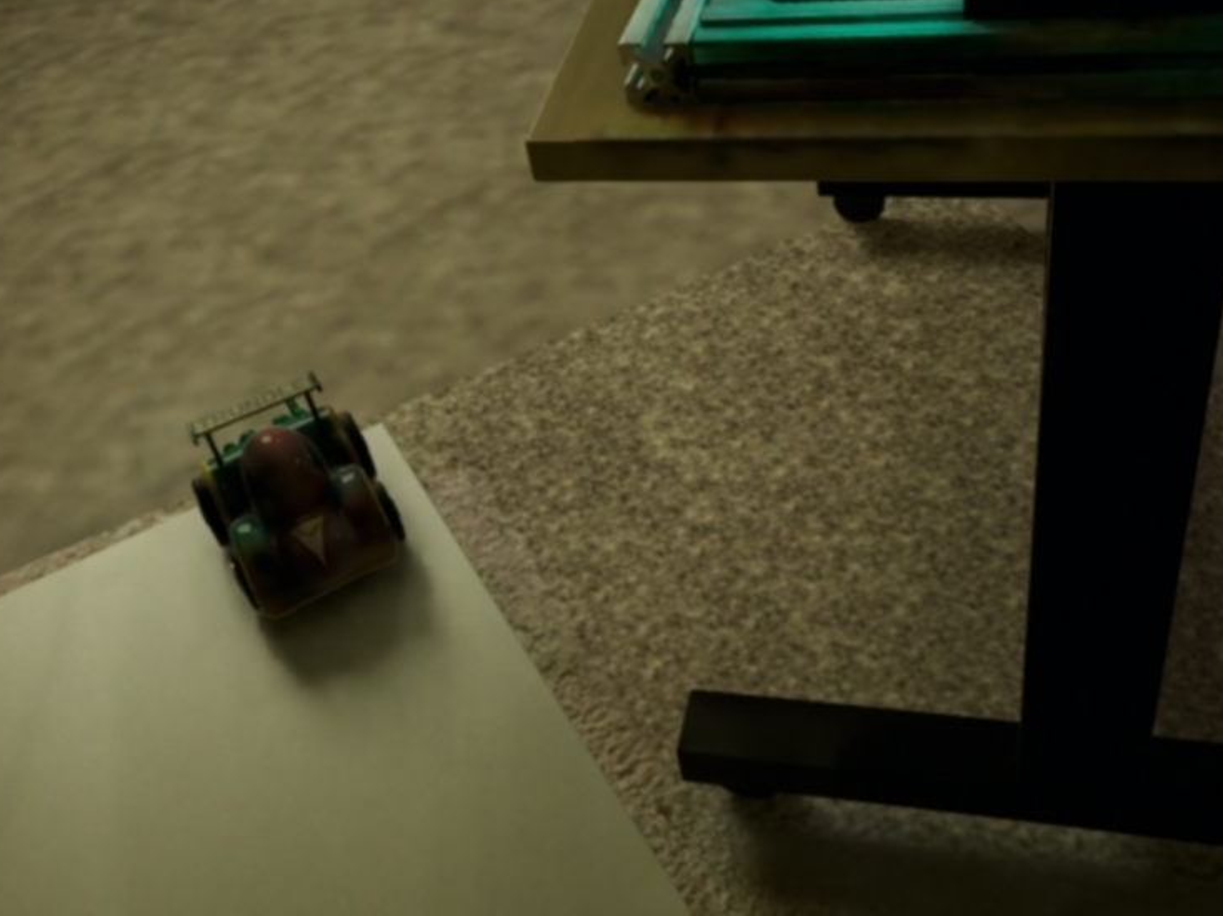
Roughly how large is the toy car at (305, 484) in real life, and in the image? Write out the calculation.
Physical size ≈ 6.4 cm
Edges: (211, 531), (369, 453)
Size in pixels = sqrt((369 - 211)^2 + (531 - 453)^2) = 176 px
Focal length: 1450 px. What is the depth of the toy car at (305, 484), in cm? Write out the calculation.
Distance from the camera = focal length * physical size / size in pixels = 1450 * 6.4 / 176 = 52.7 cm
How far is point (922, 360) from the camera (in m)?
1.650
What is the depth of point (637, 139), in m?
0.750
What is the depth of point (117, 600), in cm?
54.2
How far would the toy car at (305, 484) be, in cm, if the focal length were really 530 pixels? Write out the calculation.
Distance from the camera = focal length * physical size / size in pixels = 530 * 6.4 / 176 = 19.3 cm
